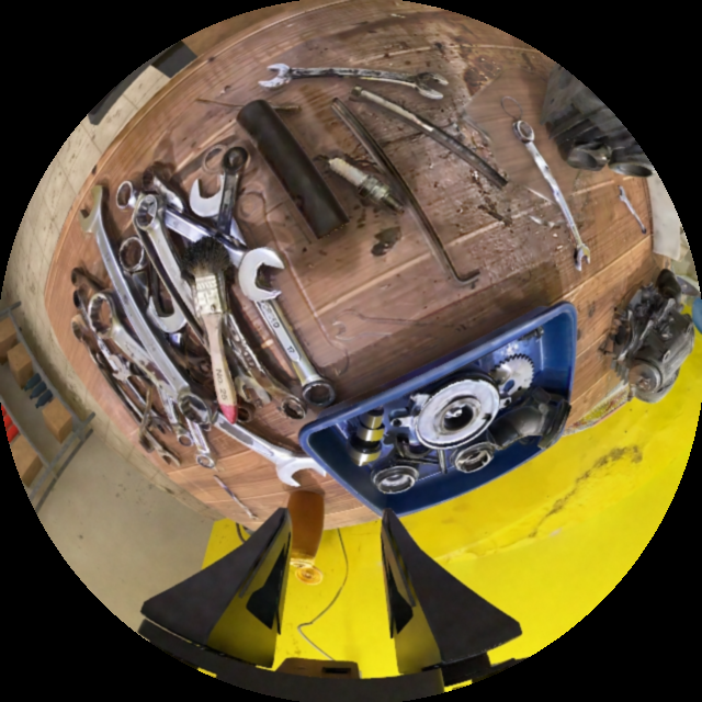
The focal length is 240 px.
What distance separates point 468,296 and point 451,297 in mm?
17

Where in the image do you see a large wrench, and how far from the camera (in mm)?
(131, 343), 161 mm

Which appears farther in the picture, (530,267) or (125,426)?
(125,426)

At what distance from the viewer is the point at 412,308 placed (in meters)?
0.187

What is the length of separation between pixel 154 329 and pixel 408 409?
0.754 feet

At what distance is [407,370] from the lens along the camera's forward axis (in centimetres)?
21.3

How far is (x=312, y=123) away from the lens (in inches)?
4.66

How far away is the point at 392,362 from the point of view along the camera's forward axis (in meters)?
0.209

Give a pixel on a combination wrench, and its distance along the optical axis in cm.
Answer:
(312,377), 20.5 cm

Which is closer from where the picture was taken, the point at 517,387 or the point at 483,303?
the point at 483,303

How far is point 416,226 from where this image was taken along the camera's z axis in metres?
0.158

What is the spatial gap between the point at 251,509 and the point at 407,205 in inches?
19.09

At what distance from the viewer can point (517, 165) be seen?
129mm

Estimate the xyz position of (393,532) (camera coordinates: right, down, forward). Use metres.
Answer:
(0.016, 0.069, 0.074)

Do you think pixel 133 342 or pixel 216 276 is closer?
pixel 216 276

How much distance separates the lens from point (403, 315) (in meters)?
0.189

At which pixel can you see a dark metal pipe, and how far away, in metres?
(309, 181), 0.120 metres

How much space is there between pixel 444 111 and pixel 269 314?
0.215 metres

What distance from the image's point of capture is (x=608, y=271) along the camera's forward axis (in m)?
0.167

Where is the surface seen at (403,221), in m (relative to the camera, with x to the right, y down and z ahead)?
(0.037, -0.093, 0.156)
